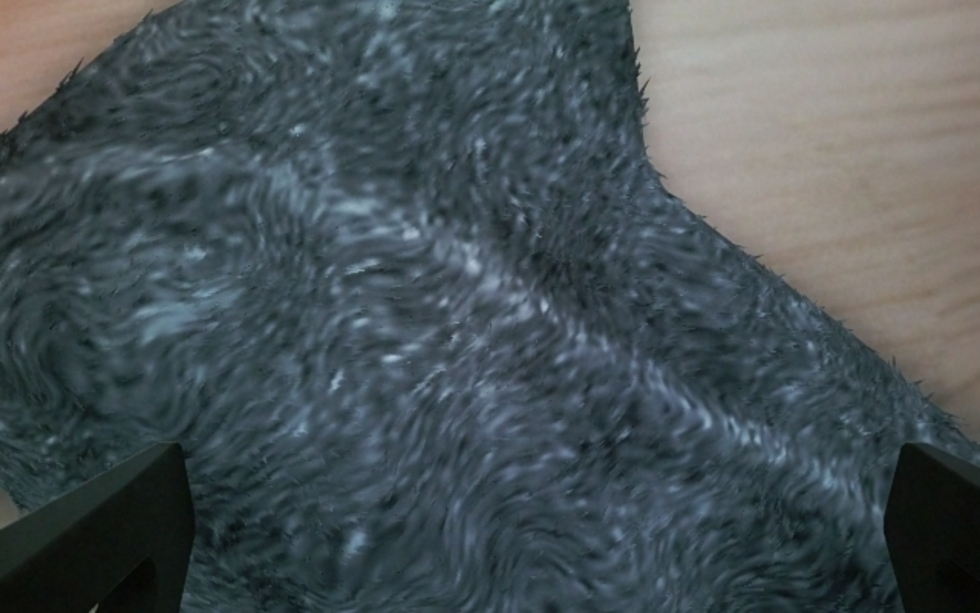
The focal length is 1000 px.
[request] How far should the end effector advance along its axis to be level with the surface at column 6, row 97 (centimeters)? No need to be exact.
[reply] ~5 centimetres
[request] How far should the end effector advance along its axis to be level with the surface at column 956, row 16 (centimeters)? No need to be exact.
[reply] ~6 centimetres
[request] How far should the end effector advance along its axis to be level with the surface at column 279, row 29 (centimeters)? No need to be exact.
[reply] ~5 centimetres
[request] Estimate how far the surface at column 6, row 97 sits to the left or right of the gripper tips. In centimeters, please. No need to be exact.
[reply] 8 centimetres left
[request] I'm aiming for the surface at column 279, row 29: left or right from here?
[reply] Left
[request] Is the surface at column 956, row 16 left or right of the gripper, and by how much (centimeters)? No need to be exact.
[reply] 7 centimetres right
